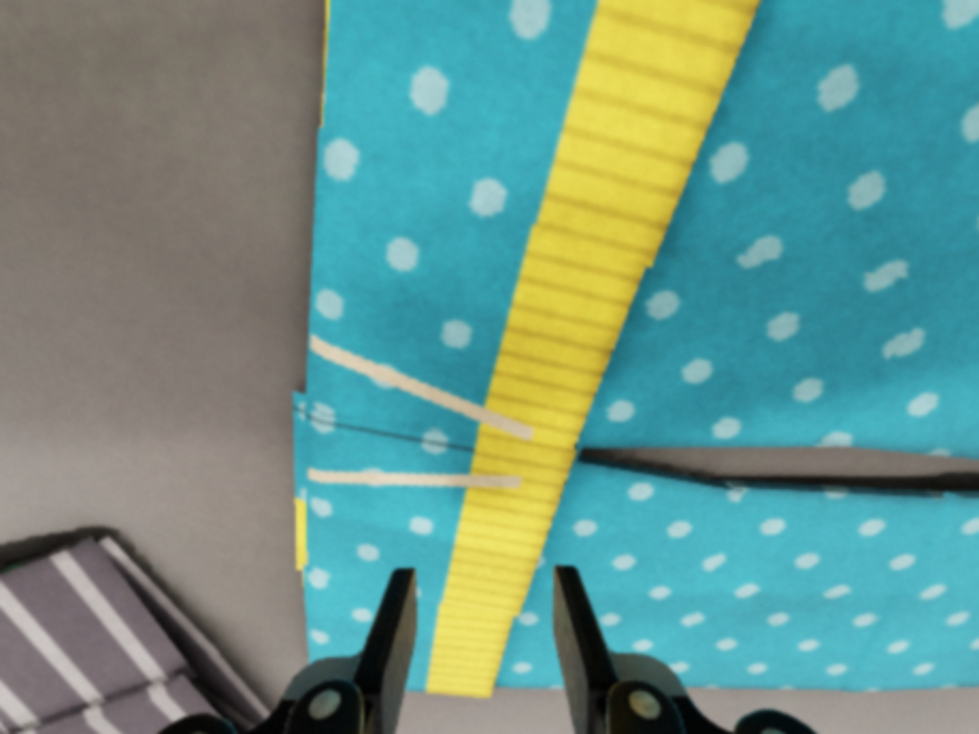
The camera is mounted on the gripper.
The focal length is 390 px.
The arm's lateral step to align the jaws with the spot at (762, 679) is 13.4 cm right.
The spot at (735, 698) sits 19.5 cm from the gripper's fingertips.
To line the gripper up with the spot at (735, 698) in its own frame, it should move 13.2 cm right and 12.0 cm down.
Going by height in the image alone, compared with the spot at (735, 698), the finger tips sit higher.
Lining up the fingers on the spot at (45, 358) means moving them 13.9 cm left and 6.6 cm up.
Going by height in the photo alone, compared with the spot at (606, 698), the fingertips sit higher.
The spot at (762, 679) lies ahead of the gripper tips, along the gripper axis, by 6.4 cm.
